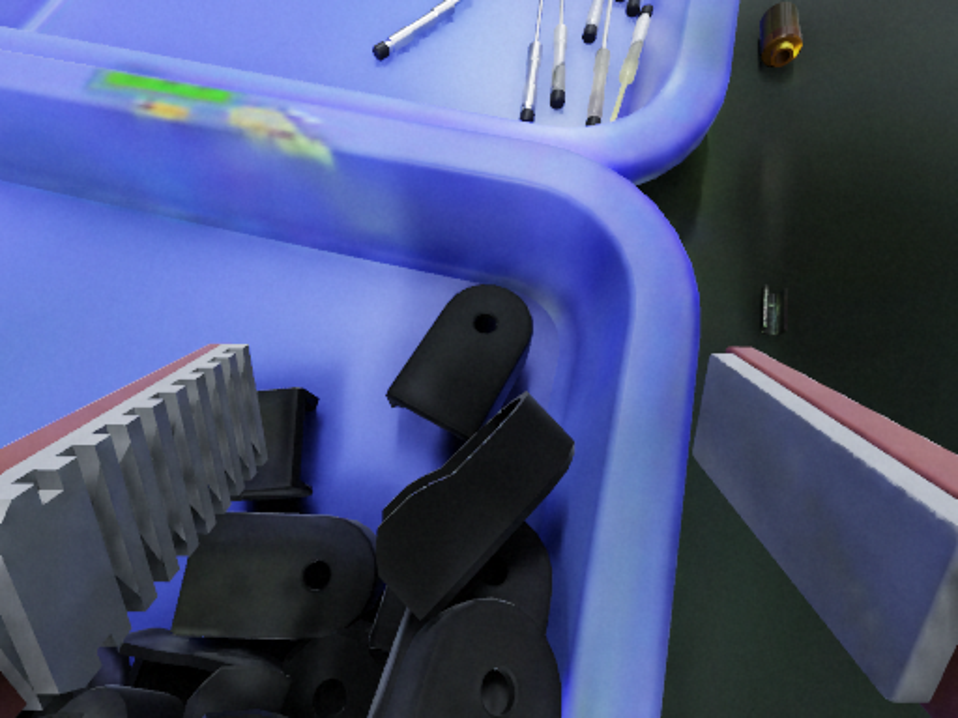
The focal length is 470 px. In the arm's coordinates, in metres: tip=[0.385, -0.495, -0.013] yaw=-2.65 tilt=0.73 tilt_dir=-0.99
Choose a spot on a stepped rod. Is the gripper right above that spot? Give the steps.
Stepped rod: pixel (631, 60)
Spot straight below the gripper: (493, 451)
Gap right in the picture ≈ 0.054 m
Gap up in the picture ≈ 0.156 m
Picture right, in the arm's axes = (cos(yaw), sin(yaw)) = (cos(-2.65), sin(-2.65)) = (-0.882, -0.472)
Picture up, in the arm's axes = (-sin(yaw), cos(yaw)) = (0.472, -0.882)
Move = gap right · picture right + gap up · picture up = 0.054 · (-0.882, -0.472) + 0.156 · (0.472, -0.882) = (0.026, -0.163) m
Goal = tip + move = (0.385, -0.495) + (0.026, -0.163) = (0.411, -0.658) m
Distance to move = √(0.026² + (-0.163)²) = 0.165 m
Lined up (within 0.02 m)? 0.165 ≥ 0.02, so no
